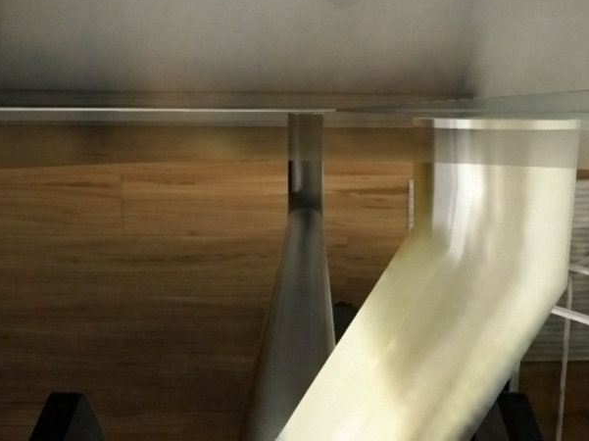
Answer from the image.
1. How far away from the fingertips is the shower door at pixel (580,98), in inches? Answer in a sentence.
The distance from the fingertips to the shower door at pixel (580,98) is 3.4 inches.
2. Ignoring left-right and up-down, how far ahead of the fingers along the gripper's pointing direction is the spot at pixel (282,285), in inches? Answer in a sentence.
To be level with the spot at pixel (282,285), the gripper must still advance 0.9 inches.
